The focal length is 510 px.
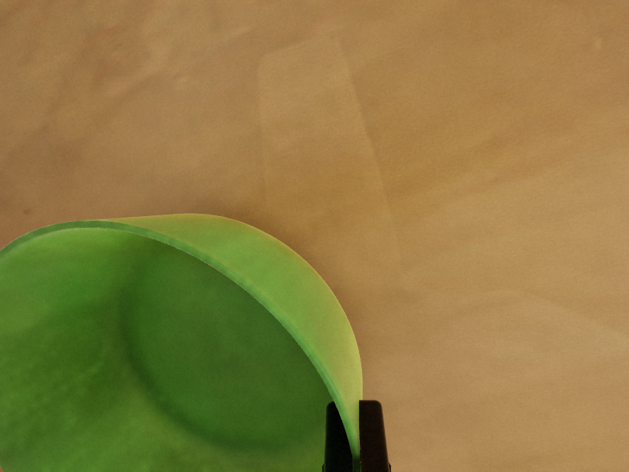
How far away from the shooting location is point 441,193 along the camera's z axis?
16.5 centimetres

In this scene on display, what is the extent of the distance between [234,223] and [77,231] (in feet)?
0.13

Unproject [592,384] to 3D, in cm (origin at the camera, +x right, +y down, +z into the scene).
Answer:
(9.6, 5.1, 17.1)

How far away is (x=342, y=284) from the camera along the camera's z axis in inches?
7.41

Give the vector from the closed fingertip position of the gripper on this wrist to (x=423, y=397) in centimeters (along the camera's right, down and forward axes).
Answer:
(3.2, 1.1, 5.8)

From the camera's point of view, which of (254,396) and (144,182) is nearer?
(254,396)

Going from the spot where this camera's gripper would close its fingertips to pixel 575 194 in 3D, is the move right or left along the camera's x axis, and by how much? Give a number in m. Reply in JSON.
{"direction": "right", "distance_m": 0.070}

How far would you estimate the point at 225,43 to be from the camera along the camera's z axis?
0.17 meters

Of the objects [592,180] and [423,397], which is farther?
[423,397]

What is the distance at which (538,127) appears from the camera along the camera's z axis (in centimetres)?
14.9

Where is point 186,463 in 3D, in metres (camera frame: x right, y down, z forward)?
(-0.047, 0.083, 0.188)

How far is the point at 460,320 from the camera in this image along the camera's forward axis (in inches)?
7.03

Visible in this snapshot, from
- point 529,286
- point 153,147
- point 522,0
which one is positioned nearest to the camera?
point 522,0

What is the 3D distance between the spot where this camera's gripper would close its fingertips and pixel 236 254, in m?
0.06

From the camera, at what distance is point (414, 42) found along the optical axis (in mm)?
152

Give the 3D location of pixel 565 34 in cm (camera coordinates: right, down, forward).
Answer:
(7.0, -5.7, 13.9)

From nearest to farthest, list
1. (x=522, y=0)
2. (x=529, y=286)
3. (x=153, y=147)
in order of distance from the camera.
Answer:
(x=522, y=0) → (x=529, y=286) → (x=153, y=147)

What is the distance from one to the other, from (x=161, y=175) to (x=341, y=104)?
7.7cm

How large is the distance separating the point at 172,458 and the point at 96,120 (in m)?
0.13

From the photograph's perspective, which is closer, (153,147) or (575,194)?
(575,194)

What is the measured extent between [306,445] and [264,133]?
109mm

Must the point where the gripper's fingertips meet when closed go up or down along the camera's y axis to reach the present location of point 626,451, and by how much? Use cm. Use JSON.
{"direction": "down", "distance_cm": 2.5}

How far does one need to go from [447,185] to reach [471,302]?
0.04m

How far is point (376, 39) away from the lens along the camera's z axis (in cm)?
15.5

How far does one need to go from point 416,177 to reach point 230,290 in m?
0.07

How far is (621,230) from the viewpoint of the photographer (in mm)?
152

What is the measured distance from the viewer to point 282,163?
179mm
